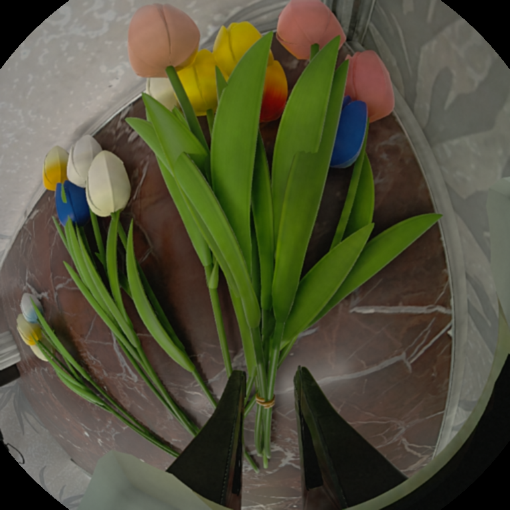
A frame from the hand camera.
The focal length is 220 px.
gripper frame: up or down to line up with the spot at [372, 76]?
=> Up.
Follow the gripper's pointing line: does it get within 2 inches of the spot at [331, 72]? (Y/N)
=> N.
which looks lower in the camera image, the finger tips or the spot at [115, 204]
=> The finger tips.
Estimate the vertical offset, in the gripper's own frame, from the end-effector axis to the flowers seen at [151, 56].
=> 5.6 inches up.
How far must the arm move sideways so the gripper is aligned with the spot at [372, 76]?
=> 2.1 inches right.
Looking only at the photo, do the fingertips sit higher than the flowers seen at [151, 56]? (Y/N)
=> N.
